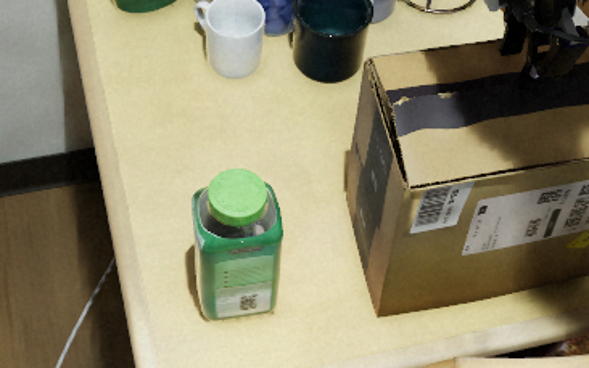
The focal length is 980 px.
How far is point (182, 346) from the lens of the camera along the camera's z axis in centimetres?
106.2

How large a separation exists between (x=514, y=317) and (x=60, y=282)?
1136mm

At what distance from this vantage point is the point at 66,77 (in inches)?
73.97

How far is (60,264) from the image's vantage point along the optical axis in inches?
78.90

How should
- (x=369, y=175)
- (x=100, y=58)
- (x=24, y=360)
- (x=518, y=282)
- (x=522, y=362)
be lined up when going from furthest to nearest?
1. (x=24, y=360)
2. (x=100, y=58)
3. (x=518, y=282)
4. (x=369, y=175)
5. (x=522, y=362)

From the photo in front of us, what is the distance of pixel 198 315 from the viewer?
3.559 feet

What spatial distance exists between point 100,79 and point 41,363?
2.633 ft

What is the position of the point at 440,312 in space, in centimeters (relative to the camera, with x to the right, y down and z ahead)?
(16.4, 14.5, 110.5)

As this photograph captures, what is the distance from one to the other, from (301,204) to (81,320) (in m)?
0.88

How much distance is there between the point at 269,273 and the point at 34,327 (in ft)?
3.44

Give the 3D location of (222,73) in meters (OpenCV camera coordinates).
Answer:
(-0.094, -0.146, 1.281)

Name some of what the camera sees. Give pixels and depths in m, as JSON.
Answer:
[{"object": "cardboard box", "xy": [428, 163], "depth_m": 0.911}, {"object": "container", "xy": [245, 282], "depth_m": 1.014}, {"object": "white mug", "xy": [237, 37], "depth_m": 1.222}, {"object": "dark teal mug", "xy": [337, 8], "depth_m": 1.307}]

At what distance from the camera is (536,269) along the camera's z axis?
109.2cm

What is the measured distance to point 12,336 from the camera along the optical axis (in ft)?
6.24

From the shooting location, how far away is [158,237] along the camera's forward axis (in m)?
1.14

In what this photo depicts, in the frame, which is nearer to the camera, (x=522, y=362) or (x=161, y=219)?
(x=522, y=362)

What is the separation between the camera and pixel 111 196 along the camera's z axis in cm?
117.2
